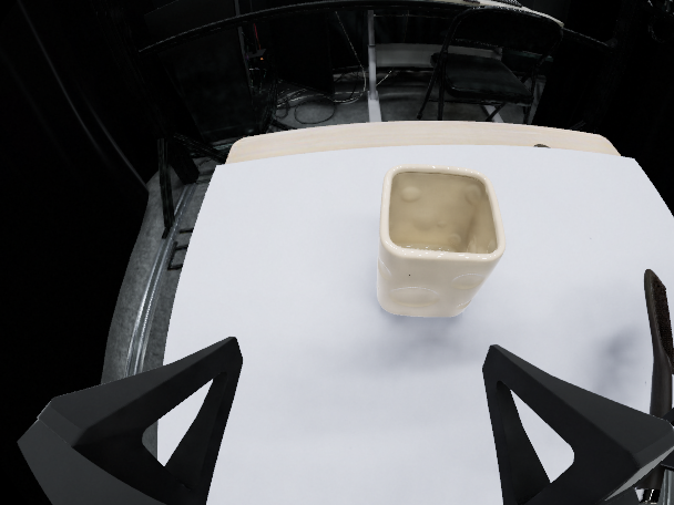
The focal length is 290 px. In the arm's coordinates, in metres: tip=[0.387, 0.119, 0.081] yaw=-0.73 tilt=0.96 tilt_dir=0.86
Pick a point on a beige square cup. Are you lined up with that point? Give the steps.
Beige square cup: at (417, 251)
Where the gripper would land if lowered vertically: (368, 388)
Gap right in the image ≈ 0.028 m
Gap up in the image ≈ 0.068 m
Image right, in the arm's axes = (cos(yaw), sin(yaw)) = (cos(-0.73), sin(-0.73)) = (0.745, -0.667)
Image up, in the arm's axes = (-sin(yaw), cos(yaw)) = (0.667, 0.745)
Move = gap right · image right + gap up · image up = 0.028 · (0.745, -0.667) + 0.068 · (0.667, 0.745) = (0.066, 0.032) m
Target = tip + move = (0.387, 0.119) + (0.066, 0.032) = (0.453, 0.151) m
Length of the move = √(0.066² + 0.032²) = 0.073 m
Lined up (within 0.02 m)? 0.073 ≥ 0.02, so no
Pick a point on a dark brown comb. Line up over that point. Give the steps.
Dark brown comb: at (659, 344)
Where the gripper would land if lowered vertically: (368, 388)
Gap right in the image ≈ 0.222 m
Gap up in the image ≈ -0.008 m, after correcting for the viewing angle (in raw pixels, the point is above the landing spot)
Image right, in the arm's axes = (cos(yaw), sin(yaw)) = (cos(-0.73), sin(-0.73)) = (0.745, -0.667)
Image up, in the arm's axes = (-sin(yaw), cos(yaw)) = (0.667, 0.745)
Move = gap right · image right + gap up · image up = 0.222 · (0.745, -0.667) + (-0.008) · (0.667, 0.745) = (0.160, -0.154) m
Target = tip + move = (0.387, 0.119) + (0.160, -0.154) = (0.547, -0.035) m
Length of the move = √(0.160² + (-0.154)²) = 0.222 m
Lined up before moving (within 0.02 m)? 0.222 ≥ 0.02, so no
